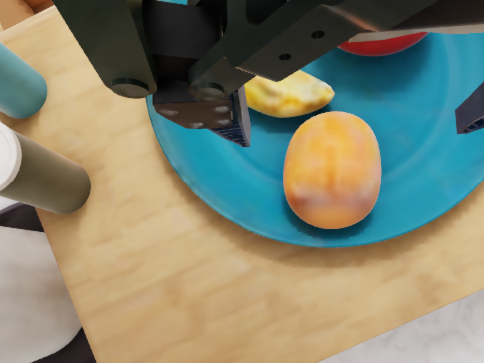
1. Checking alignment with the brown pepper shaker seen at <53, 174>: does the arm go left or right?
From what I can see, left.
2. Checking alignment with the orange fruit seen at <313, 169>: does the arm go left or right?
From what I can see, left.
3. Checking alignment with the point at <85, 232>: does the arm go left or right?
From what I can see, left.
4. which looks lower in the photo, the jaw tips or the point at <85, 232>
The point at <85, 232> is lower in the photo.
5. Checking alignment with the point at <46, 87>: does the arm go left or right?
From what I can see, left.
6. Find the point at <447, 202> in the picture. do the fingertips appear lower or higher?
The fingertips are higher in the picture.
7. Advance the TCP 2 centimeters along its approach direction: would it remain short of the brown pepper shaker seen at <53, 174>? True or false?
true
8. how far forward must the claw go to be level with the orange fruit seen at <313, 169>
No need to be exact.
Around 0.04 meters to go.
